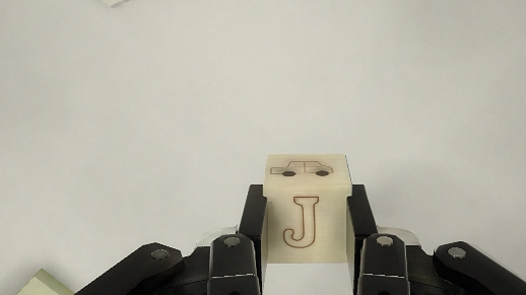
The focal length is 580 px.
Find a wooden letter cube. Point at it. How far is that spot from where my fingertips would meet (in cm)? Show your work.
Where the fingertips would meet: pixel (307, 210), depth ≈ 20.4 cm
Wooden letter cube: pixel (301, 208), depth ≈ 19.0 cm
Forward = object depth − fingertip depth = 19.0 − 20.4 = -1.4 cm
Right of the fingertips ≈ -0.2 cm
Down from the fingertips ≈ -0.3 cm
Distance = √(forward² + right² + down²) = √((-1.4)² + (-0.2)² + (-0.3)²) = 1.4 cm
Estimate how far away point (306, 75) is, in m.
0.290
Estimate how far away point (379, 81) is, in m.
0.291
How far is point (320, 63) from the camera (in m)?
0.289
